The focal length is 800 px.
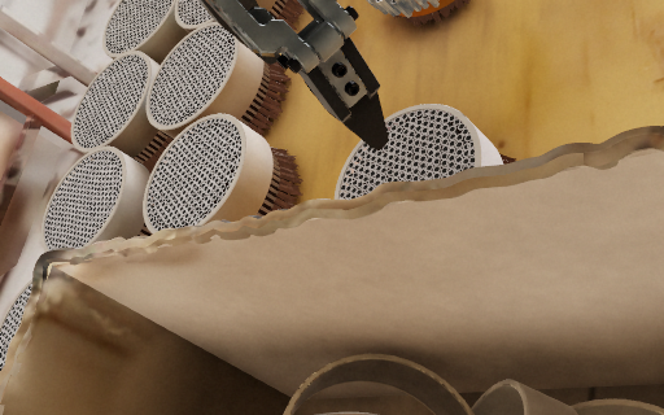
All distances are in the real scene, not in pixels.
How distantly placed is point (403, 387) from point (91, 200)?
1.039ft

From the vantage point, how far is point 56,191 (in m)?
0.614

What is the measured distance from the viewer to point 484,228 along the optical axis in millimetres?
238

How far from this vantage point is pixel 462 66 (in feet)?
1.621

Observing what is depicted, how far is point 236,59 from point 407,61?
11.9cm

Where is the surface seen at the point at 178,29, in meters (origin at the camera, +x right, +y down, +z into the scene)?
(-0.125, -0.145, 0.649)

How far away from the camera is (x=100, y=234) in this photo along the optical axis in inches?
21.60

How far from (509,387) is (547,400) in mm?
22

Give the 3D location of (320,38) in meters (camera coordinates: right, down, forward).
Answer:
(-0.004, -0.056, 0.263)

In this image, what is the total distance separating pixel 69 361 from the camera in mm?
331

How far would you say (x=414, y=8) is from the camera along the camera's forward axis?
511mm

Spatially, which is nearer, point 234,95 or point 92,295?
point 92,295

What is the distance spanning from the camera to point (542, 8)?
47.6cm

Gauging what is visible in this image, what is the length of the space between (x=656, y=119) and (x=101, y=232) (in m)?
0.360

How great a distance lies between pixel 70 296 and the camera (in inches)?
13.16

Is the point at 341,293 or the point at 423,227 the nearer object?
the point at 423,227

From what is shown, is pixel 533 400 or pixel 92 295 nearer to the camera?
pixel 533 400
